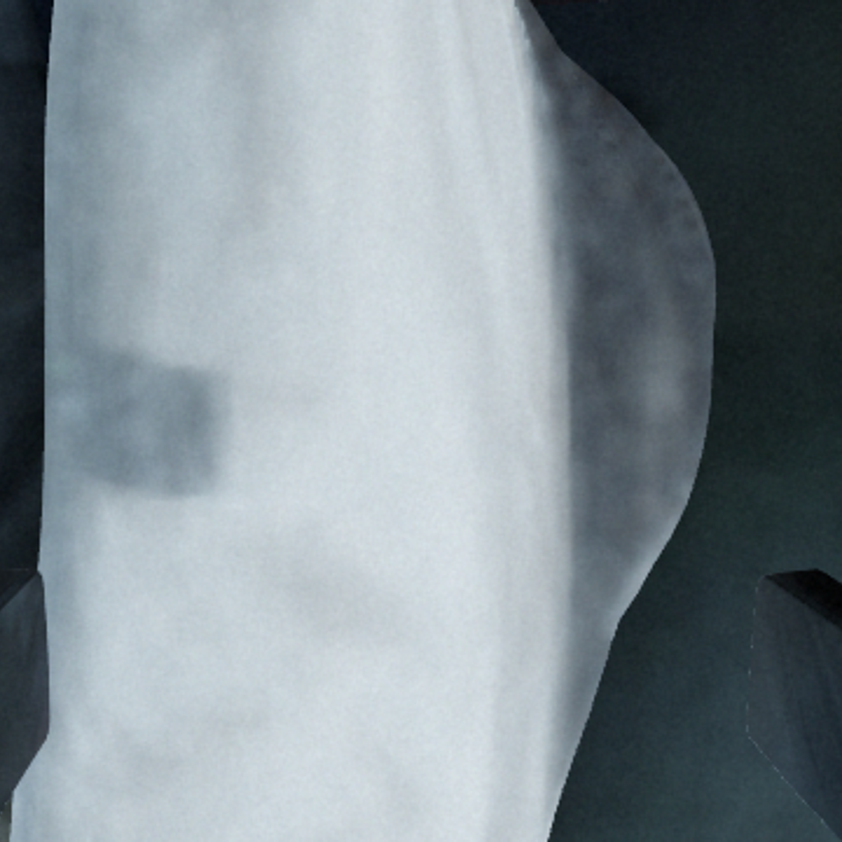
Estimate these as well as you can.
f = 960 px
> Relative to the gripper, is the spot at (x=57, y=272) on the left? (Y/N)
Y
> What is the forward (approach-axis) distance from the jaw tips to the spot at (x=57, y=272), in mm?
53 mm
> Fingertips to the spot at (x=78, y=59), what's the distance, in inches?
4.3 in
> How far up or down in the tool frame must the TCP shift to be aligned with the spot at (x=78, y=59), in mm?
81 mm up
